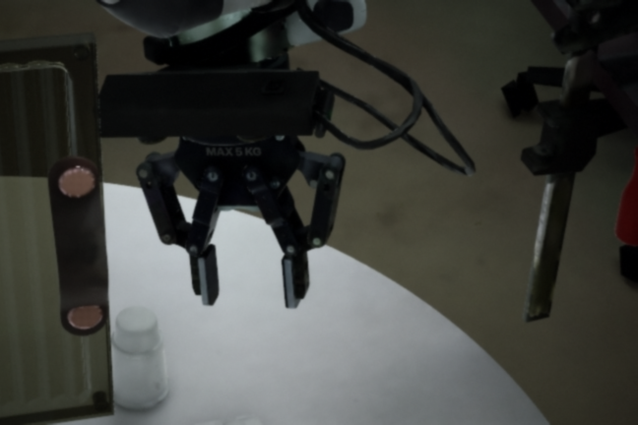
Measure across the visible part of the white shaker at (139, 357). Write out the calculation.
Real size ~ 7.8 cm
Opposite edges: (137, 306), (142, 409)
Size in the image = sqrt((142 - 137)**2 + (409 - 306)**2) = 103 px
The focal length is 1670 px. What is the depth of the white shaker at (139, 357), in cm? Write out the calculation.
Distance = focal length * real size / size in the image = 1670 * 7.8 / 103 = 126.5 cm
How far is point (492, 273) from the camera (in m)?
2.46
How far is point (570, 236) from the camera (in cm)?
252.2
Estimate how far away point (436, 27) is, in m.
2.98
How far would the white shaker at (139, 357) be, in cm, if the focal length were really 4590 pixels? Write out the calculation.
Distance = focal length * real size / size in the image = 4590 * 7.8 / 103 = 347.6 cm
